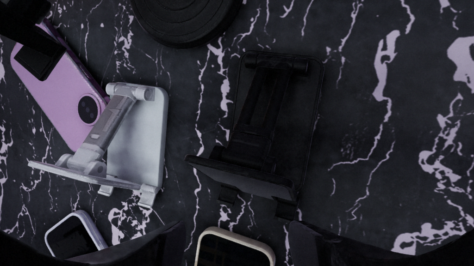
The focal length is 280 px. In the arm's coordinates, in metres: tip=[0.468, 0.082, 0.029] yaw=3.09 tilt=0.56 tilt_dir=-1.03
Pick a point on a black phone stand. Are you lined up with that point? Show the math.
Black phone stand: pixel (290, 79)
Where the gripper would land: (262, 184)
Error right in the image ≈ 0.005 m
Error up in the image ≈ 0.067 m
Image right, in the arm's axes = (cos(yaw), sin(yaw)) = (cos(3.09), sin(3.09)) = (-0.999, 0.052)
Image up, in the arm's axes = (-sin(yaw), cos(yaw)) = (-0.052, -0.999)
Move = error right · image right + error up · image up = 0.005 · (-0.999, 0.052) + 0.067 · (-0.052, -0.999) = (-0.008, -0.067) m
Target = tip + move = (0.468, 0.082) + (-0.008, -0.067) = (0.460, 0.015) m
Distance to move = √((-0.008)² + (-0.067)²) = 0.067 m
Lined up (within 0.02 m)? 0.067 ≥ 0.02, so no
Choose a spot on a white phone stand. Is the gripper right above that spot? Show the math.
White phone stand: pixel (128, 108)
Where the gripper would land: (262, 184)
Error right in the image ≈ -0.138 m
Error up in the image ≈ 0.043 m
Image right, in the arm's axes = (cos(yaw), sin(yaw)) = (cos(3.09), sin(3.09)) = (-0.999, 0.052)
Image up, in the arm's axes = (-sin(yaw), cos(yaw)) = (-0.052, -0.999)
Move = error right · image right + error up · image up = -0.138 · (-0.999, 0.052) + 0.043 · (-0.052, -0.999) = (0.136, -0.050) m
Target = tip + move = (0.468, 0.082) + (0.136, -0.050) = (0.604, 0.032) m
Distance to move = √(0.136² + (-0.050)²) = 0.145 m
Lined up (within 0.02 m)? 0.145 ≥ 0.02, so no
